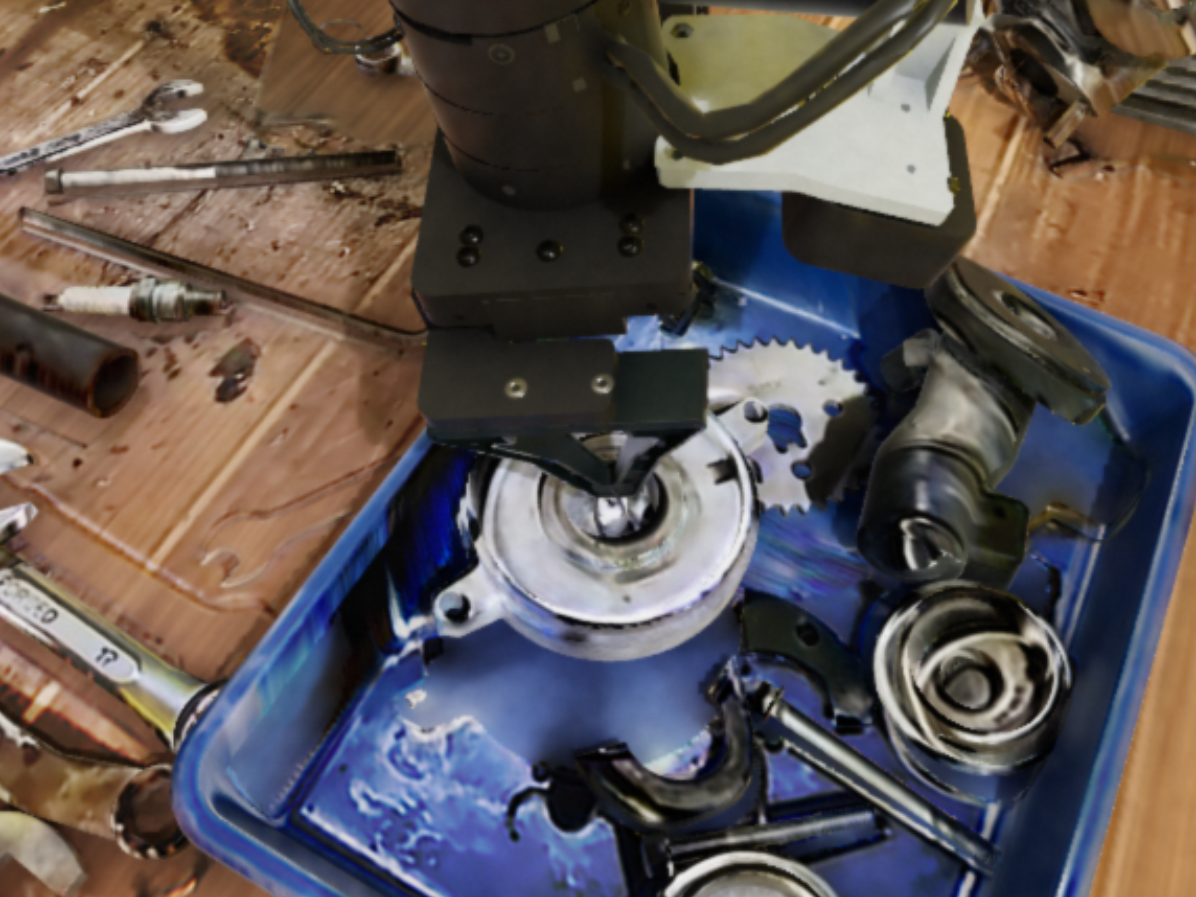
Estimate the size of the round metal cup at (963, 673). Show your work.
Actual span ≈ 5.6 cm
Endpoints: (874, 645), (1063, 706)
Span in pixels = √((1063 - 874)² + (706 - 645)²) = 199 px
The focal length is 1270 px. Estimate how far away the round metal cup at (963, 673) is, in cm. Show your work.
Depth = focal length · actual span / span in pixels = 1270 · 5.6 / 199 = 35.7 cm
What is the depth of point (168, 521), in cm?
41.2
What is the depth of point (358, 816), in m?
0.35
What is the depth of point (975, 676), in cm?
38.1
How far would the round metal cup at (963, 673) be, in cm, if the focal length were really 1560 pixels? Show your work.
Depth = focal length · actual span / span in pixels = 1560 · 5.6 / 199 = 43.9 cm
